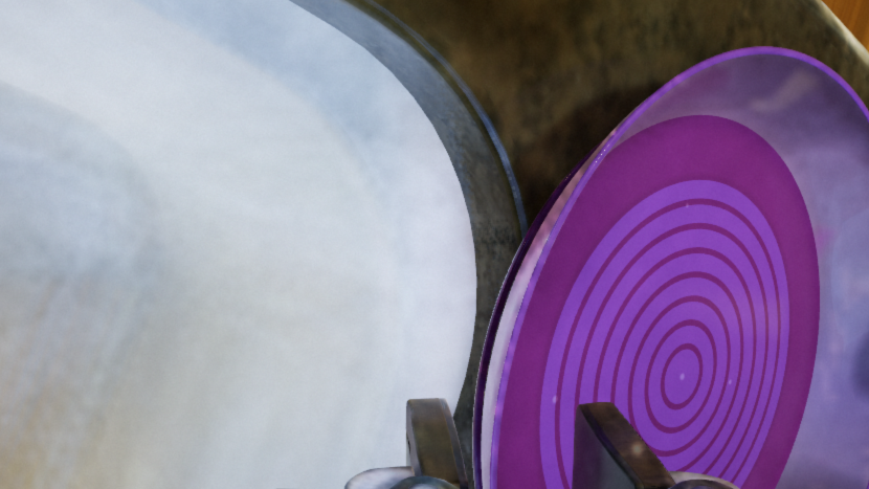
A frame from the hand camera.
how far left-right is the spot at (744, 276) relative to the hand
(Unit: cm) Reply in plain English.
9.1 centimeters right, more or less.
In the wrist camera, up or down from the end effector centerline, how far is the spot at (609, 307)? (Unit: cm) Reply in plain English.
It's 1.3 centimeters up.
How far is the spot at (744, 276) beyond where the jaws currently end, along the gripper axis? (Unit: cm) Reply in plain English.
Around 9.0 centimeters forward.
